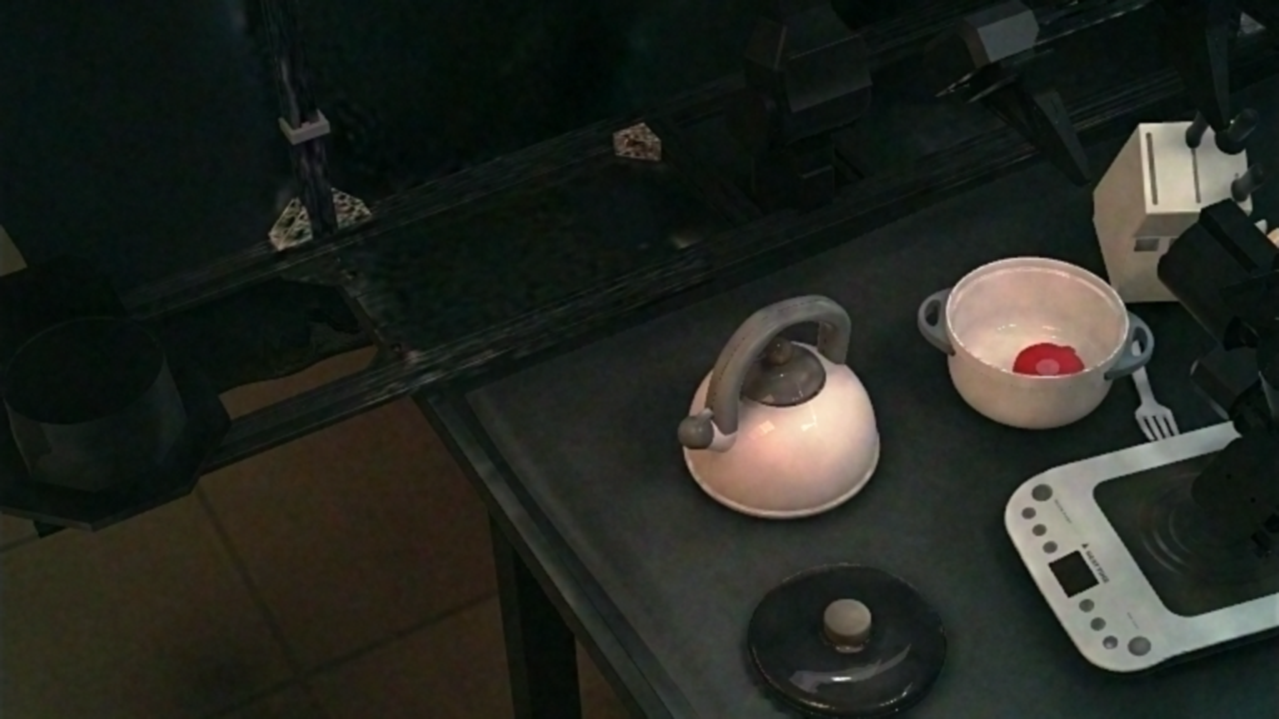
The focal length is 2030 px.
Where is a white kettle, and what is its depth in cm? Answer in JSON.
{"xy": [776, 481], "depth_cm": 124.7}
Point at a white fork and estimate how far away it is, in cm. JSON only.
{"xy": [1139, 378], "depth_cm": 134.0}
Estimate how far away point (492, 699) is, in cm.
212.1
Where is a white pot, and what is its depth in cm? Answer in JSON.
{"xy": [1074, 310], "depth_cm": 136.0}
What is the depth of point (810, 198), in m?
1.454
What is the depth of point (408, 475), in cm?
236.4
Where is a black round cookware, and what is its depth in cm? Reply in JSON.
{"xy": [866, 648], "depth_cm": 117.0}
